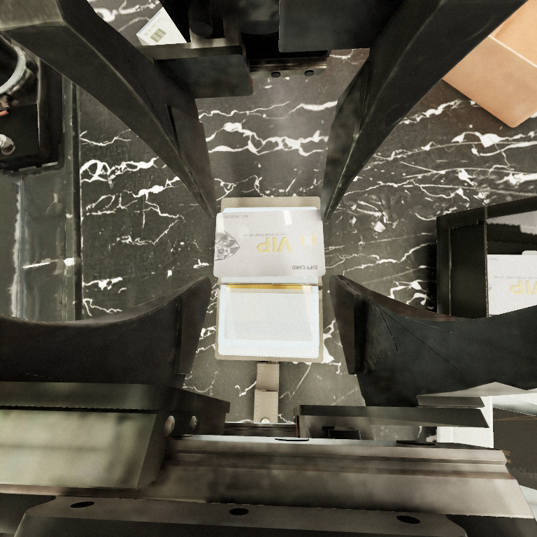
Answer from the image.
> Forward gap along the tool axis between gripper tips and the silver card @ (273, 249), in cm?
2.2 cm
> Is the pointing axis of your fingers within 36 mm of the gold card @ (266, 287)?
no
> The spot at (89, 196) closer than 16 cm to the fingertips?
no
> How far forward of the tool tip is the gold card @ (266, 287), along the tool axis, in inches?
0.8 in
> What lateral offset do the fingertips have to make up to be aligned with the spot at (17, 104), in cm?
28.6 cm to the left
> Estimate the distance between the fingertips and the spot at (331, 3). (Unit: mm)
120 mm
